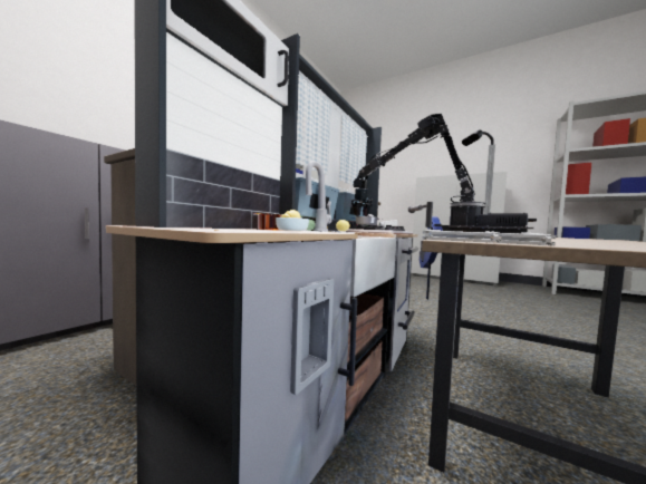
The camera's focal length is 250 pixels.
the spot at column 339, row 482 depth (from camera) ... 53.0 cm
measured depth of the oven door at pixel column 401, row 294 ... 103.9 cm
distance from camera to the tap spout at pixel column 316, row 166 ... 80.5 cm
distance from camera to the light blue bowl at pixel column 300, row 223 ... 56.0 cm
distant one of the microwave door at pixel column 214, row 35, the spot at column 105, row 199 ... the spot at column 105, row 199
